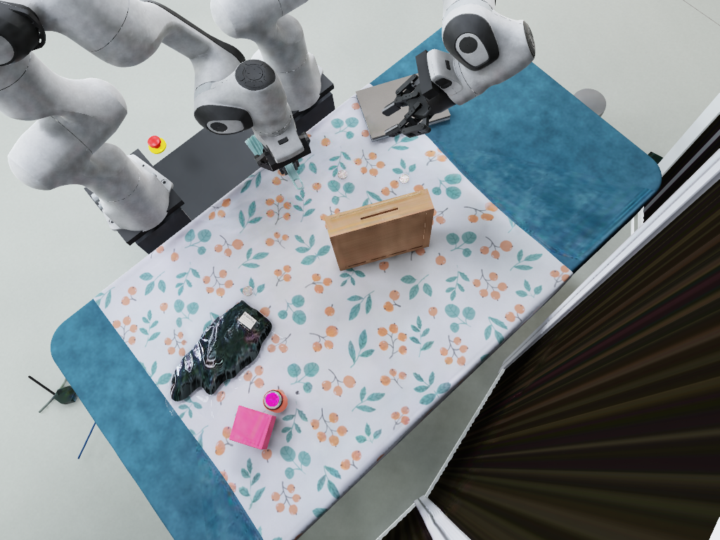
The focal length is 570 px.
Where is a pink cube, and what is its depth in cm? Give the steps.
Pixel: (249, 425)
Opposite edges: (234, 422), (271, 433)
Span in pixels = sqrt((271 - 234)^2 + (433 - 422)^2) = 39 px
Actual span: about 8.4 cm
Distance = focal length * actual span / span in pixels = 570 * 8.4 / 39 = 122.8 cm
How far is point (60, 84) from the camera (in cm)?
101.6
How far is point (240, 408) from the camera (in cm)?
120.2
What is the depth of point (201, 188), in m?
2.092
